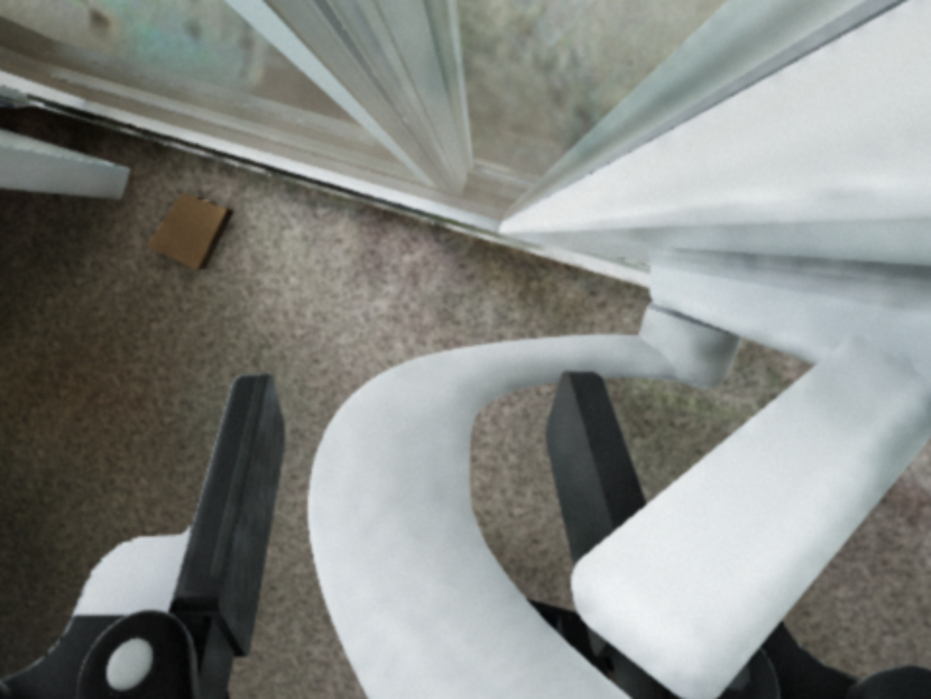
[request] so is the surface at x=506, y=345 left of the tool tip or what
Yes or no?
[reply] no
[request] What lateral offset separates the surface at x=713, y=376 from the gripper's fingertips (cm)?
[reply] right 7.4 centimeters
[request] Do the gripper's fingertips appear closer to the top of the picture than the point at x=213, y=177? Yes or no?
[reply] no
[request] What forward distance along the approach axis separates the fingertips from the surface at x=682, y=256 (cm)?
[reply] 3.0 centimeters
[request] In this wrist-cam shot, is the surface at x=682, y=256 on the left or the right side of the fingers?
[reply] right
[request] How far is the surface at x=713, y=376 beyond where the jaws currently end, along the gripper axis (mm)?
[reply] 21 millimeters
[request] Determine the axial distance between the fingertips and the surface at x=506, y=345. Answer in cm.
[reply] 2.5 centimeters
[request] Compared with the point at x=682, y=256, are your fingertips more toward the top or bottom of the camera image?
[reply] bottom
